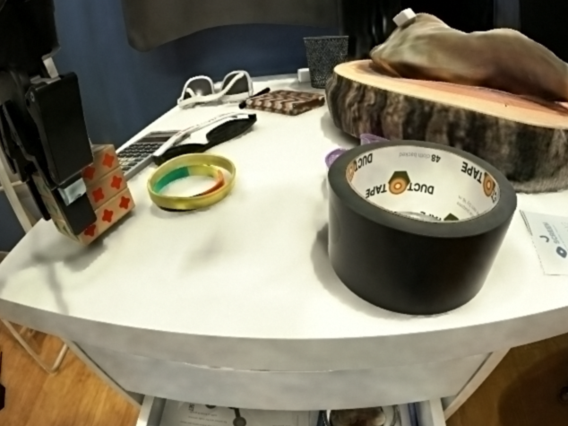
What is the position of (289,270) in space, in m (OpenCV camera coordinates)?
(0.003, 0.031, 0.165)

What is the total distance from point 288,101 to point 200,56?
48.9 centimetres

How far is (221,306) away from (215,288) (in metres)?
0.014

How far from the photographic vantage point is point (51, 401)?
2.391 ft

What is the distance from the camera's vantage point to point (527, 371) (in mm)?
662

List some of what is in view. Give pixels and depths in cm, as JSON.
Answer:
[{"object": "white sunglasses", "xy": [199, 95], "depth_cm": 53.7}, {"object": "black cylinder", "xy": [482, 200], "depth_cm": 14.3}, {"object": "yellow wristband", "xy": [182, 160], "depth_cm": 25.1}, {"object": "wipe sachet", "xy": [565, 247], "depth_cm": 13.8}]

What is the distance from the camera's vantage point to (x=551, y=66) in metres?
0.173

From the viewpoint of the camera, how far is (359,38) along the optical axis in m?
0.531

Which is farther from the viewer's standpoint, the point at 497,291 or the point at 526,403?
the point at 526,403

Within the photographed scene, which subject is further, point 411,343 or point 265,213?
point 265,213

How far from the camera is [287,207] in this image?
217mm

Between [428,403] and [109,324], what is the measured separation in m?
0.292

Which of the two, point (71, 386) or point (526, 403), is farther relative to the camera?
point (71, 386)

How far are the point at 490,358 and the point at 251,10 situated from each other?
703 mm

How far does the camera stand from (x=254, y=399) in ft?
0.720

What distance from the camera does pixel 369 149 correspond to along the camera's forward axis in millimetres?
171

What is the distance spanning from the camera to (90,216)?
187 mm

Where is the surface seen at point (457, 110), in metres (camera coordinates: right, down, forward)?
(0.129, -0.077, 0.194)
